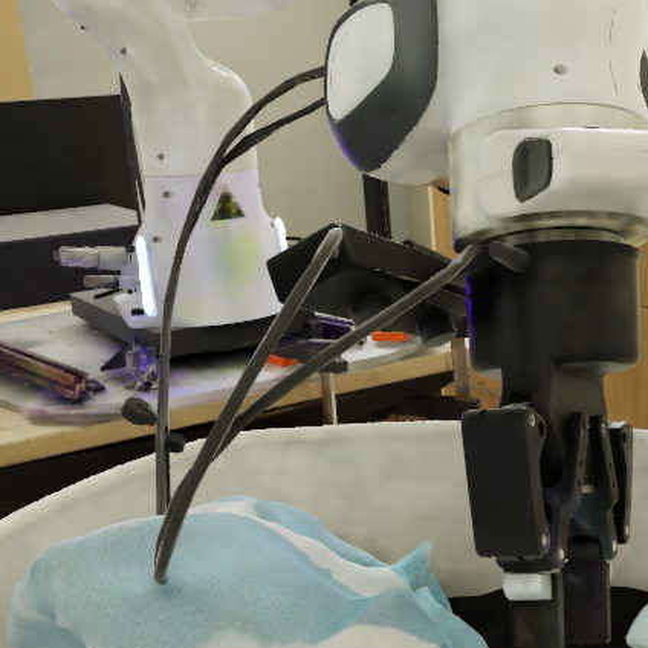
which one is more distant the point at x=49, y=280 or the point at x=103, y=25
the point at x=49, y=280

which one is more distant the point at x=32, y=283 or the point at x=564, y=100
the point at x=32, y=283

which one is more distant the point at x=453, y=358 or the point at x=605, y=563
the point at x=453, y=358

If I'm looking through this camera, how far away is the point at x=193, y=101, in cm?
~105.7 cm

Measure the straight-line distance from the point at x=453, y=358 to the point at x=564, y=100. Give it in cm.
~68.6 cm

